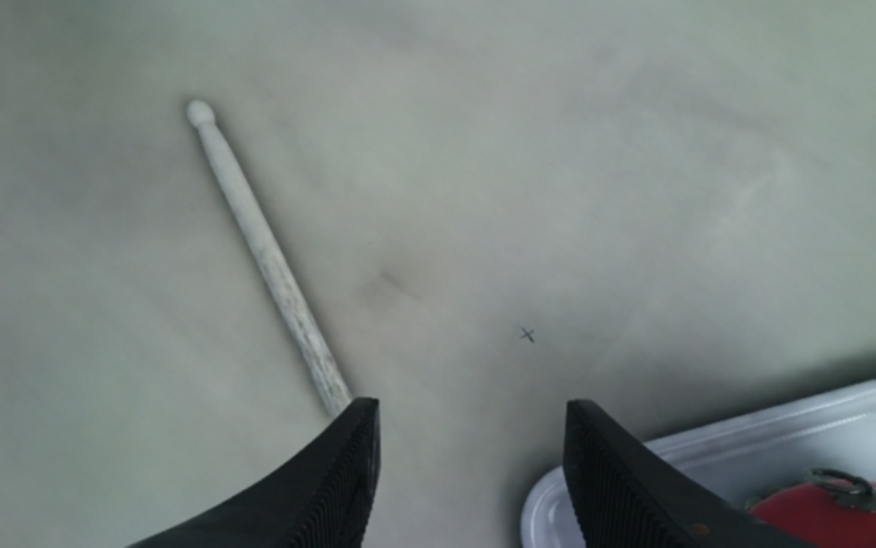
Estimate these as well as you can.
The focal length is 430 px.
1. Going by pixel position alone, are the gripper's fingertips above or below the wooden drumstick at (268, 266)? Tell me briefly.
In the image, the gripper's fingertips are below the wooden drumstick at (268, 266).
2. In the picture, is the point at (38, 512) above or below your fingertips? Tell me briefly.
The point at (38, 512) appears below the fingertips in the picture.
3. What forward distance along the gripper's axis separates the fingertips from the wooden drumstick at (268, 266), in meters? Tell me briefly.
That'd be 0.124 m.
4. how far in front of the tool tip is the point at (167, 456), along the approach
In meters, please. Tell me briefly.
It's 0.094 m.
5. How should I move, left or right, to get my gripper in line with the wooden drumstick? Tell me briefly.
Should be left.
